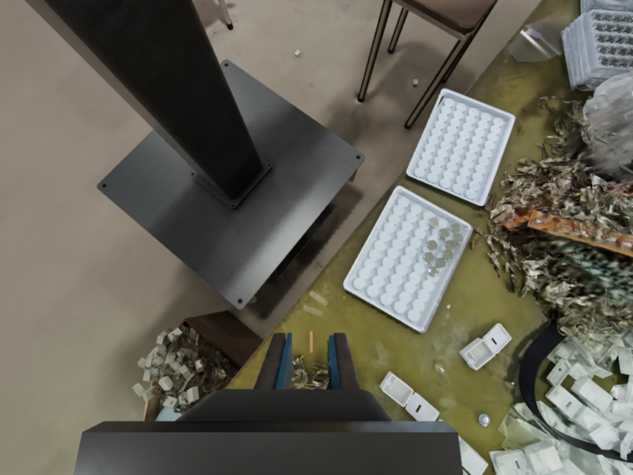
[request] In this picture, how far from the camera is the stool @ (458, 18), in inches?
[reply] 27.2 in
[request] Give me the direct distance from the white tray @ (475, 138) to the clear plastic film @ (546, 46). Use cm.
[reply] 17.1 cm
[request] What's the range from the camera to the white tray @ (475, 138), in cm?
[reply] 32.1 cm
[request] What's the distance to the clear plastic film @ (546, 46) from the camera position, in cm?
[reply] 34.6 cm
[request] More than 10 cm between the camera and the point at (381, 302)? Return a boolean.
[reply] true
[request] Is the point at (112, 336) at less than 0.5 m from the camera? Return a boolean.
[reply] false
